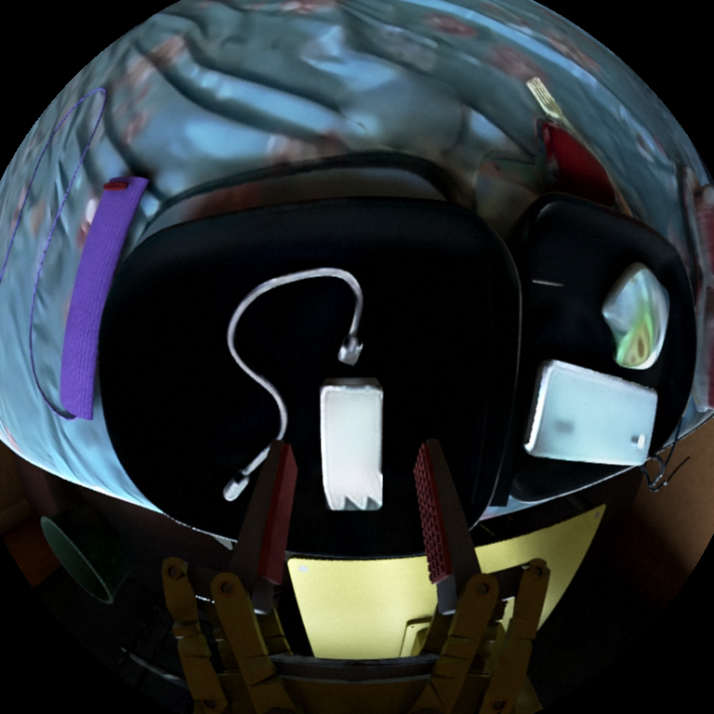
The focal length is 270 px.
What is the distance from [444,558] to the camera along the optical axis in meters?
0.068

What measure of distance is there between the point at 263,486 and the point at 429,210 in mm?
133

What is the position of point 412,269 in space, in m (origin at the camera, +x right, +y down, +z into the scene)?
(0.030, -0.047, 0.140)

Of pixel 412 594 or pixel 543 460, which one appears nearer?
pixel 543 460

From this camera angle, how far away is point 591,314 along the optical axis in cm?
14.3

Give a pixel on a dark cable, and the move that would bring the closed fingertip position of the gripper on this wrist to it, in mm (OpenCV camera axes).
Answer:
(650, 454), offset (251, 39, 9)

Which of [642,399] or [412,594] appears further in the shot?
[412,594]

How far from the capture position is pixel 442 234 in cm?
12.1

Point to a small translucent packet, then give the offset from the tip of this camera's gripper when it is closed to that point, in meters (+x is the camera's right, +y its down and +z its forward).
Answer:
(644, 296), offset (0.207, -0.087, -0.002)

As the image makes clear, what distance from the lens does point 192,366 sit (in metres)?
0.158

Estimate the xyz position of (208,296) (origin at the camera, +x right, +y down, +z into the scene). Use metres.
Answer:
(-0.093, -0.038, 0.152)

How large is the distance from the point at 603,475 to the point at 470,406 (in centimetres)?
14.3

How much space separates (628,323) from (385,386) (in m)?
0.180

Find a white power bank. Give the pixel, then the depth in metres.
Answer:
[614, 415], 0.129 metres

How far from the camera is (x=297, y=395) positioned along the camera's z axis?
6.12 inches

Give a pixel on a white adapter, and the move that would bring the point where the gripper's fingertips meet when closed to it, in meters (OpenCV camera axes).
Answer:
[356,476], offset (0.001, 0.019, 0.019)

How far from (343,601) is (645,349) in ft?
1.467

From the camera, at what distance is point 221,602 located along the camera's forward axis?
0.049 m

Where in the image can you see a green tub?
(116, 548)

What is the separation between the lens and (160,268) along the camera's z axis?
0.133m

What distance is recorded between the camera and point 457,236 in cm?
11.9
